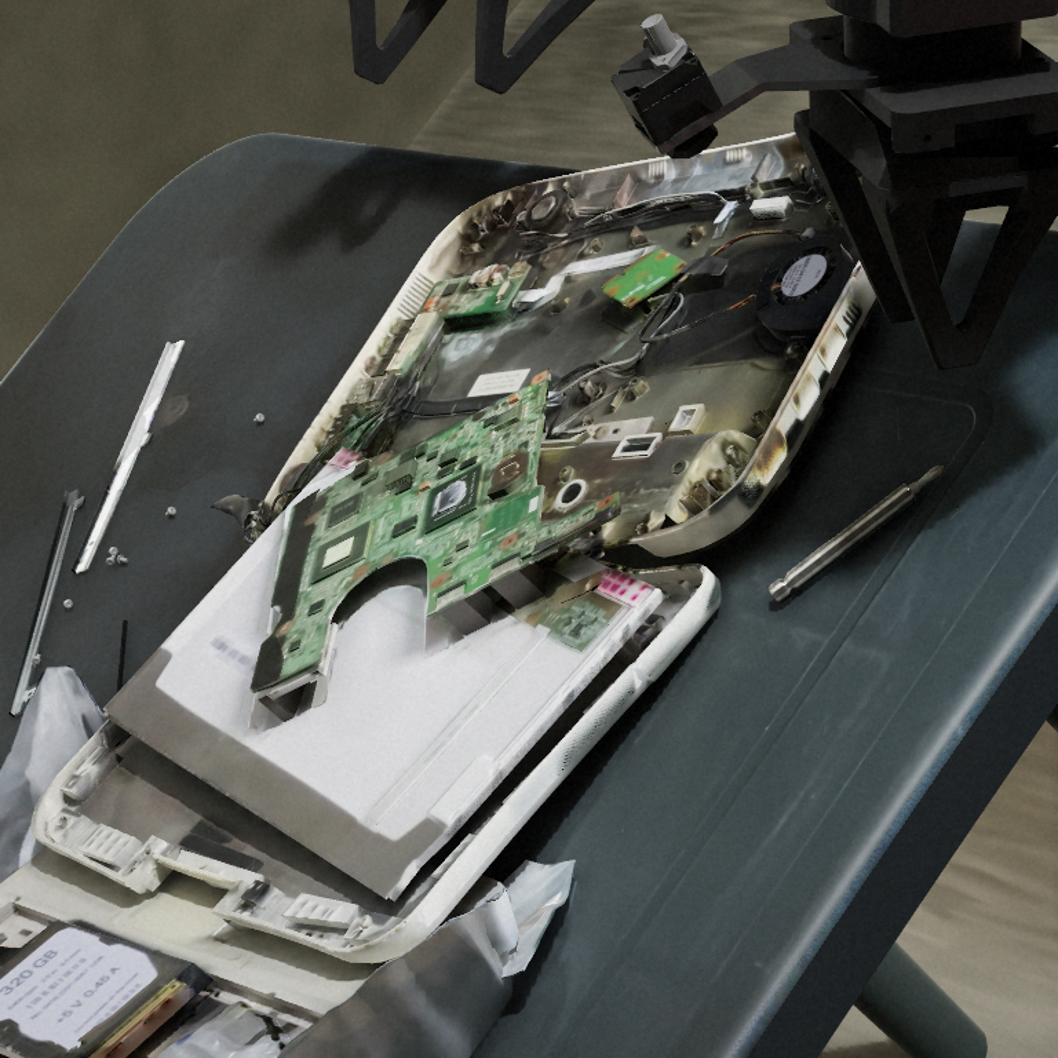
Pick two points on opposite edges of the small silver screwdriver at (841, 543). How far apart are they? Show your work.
True size ~ 7.5 cm
Endpoints: (774, 596), (943, 465)
Size in pixels = sqrt((943 - 774)**2 + (596 - 465)**2) = 214 px
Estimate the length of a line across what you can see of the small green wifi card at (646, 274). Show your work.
True size ~ 3.1 cm
Endpoints: (613, 298), (674, 255)
Size in pixels = sqrt((674 - 613)**2 + (298 - 255)**2) = 75 px
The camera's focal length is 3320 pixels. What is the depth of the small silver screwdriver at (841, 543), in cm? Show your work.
Depth = focal length * true size / size in pixels = 3320 * 7.5 / 214 = 116.4 cm
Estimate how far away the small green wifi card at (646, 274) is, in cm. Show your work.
Depth = focal length * true size / size in pixels = 3320 * 3.1 / 75 = 137.2 cm
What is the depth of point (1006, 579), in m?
1.103
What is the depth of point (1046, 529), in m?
1.107
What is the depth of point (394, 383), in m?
1.411
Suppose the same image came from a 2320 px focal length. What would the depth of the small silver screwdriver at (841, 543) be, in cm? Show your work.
Depth = focal length * true size / size in pixels = 2320 * 7.5 / 214 = 81.3 cm
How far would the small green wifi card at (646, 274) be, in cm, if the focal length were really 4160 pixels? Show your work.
Depth = focal length * true size / size in pixels = 4160 * 3.1 / 75 = 171.9 cm
